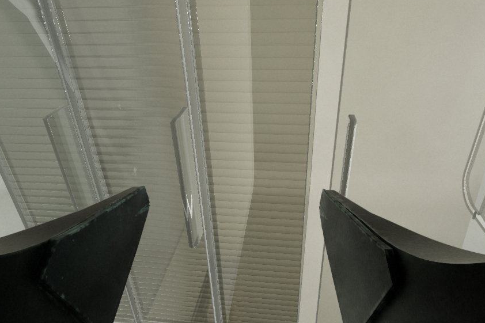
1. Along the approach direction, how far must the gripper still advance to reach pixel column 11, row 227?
0.6 cm more.
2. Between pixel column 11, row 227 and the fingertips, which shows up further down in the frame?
Pixel column 11, row 227 is further down in the frame.
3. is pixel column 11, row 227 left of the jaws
Yes
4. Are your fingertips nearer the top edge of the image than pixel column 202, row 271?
Yes.
